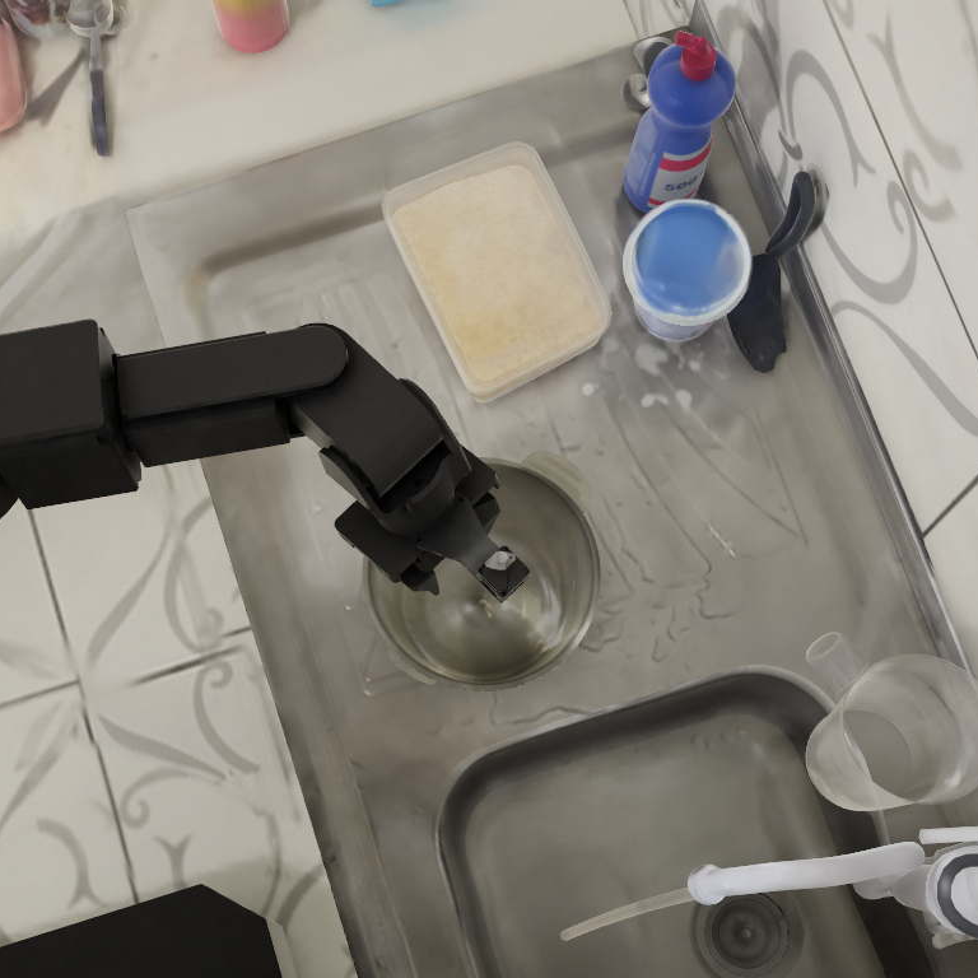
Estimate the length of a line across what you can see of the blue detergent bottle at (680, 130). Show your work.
True span ~ 6.5 cm
Endpoints: (640, 120), (712, 138)
Span in the image = sqrt((712 - 640)**2 + (138 - 120)**2) = 74 px
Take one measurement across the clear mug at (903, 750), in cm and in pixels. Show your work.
True span ~ 11.3 cm
Endpoints: (903, 654), (903, 806)
Span in the image = 806 - 654 = 152 px
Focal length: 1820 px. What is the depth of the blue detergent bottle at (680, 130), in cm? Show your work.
Distance from the camera = focal length * true span / span in the image = 1820 * 6.5 / 74 = 159.9 cm
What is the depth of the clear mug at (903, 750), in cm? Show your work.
Distance from the camera = focal length * true span / span in the image = 1820 * 11.3 / 152 = 135.3 cm
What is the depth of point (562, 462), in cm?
145.7
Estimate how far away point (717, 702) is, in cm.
159.7
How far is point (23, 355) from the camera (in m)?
1.16
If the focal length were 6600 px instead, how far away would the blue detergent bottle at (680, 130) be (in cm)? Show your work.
Distance from the camera = focal length * true span / span in the image = 6600 * 6.5 / 74 = 579.7 cm
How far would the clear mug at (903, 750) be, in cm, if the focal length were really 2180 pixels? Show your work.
Distance from the camera = focal length * true span / span in the image = 2180 * 11.3 / 152 = 162.1 cm
